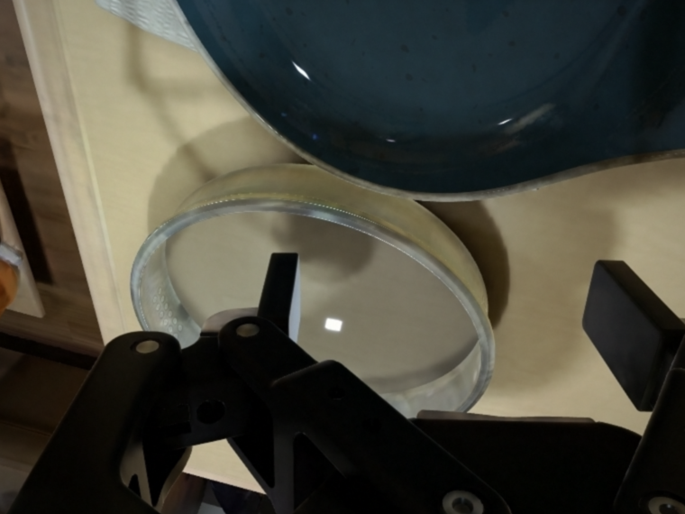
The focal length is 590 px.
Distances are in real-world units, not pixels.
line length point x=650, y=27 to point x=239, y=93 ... 0.139 meters
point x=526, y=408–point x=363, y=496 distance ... 0.335 meters
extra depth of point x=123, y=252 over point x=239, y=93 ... 0.138 meters
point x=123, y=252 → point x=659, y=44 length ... 0.304 meters
